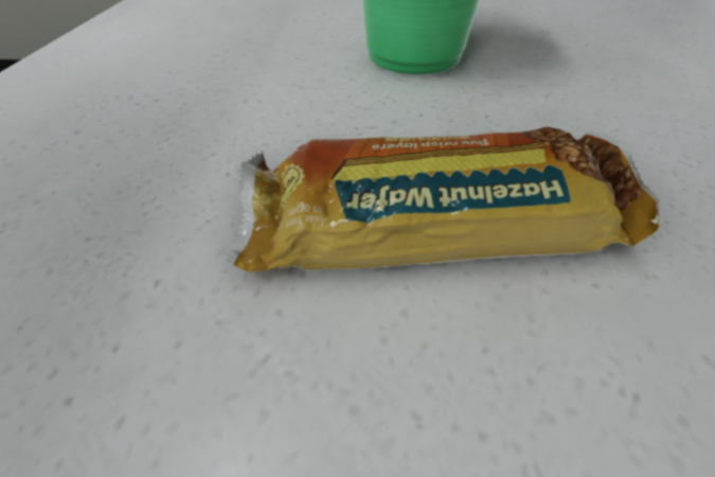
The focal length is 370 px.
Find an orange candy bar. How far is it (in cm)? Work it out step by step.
Pixel: (524, 201)
Opposite edges: (244, 208), (649, 187)
Apparent size = √((649 − 244)² + (208 − 187)²) = 406 px
Real size ≈ 11.9 cm
Depth = focal length × real size ÷ apparent size = 370 × 11.9 ÷ 406 = 10.8 cm
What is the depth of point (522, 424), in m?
0.08
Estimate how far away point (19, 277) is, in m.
0.11
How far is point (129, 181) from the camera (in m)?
0.14
